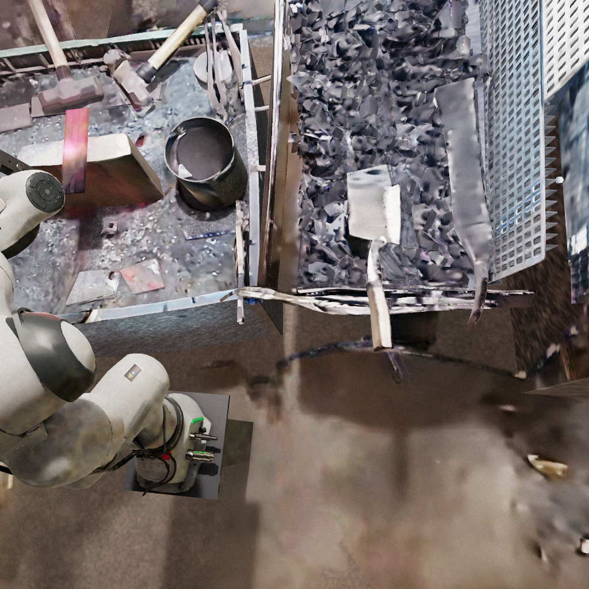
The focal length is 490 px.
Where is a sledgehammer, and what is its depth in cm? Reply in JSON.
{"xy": [64, 95], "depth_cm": 159.9}
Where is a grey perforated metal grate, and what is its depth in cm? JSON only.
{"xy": [523, 244], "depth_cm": 94.6}
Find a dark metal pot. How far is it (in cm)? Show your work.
Position in the image: (214, 167)
Edge pixels: (176, 125), (241, 194)
Apparent span = √((241 − 176)² + (194 − 125)²) = 95 px
Physical span ≈ 26.6 cm
Distance = focal length × physical span ÷ apparent span = 490 × 26.6 ÷ 95 = 137.2 cm
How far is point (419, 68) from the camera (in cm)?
120.8
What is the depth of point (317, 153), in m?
1.218
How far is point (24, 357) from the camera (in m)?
0.518
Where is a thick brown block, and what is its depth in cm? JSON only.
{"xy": [136, 183], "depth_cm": 142.7}
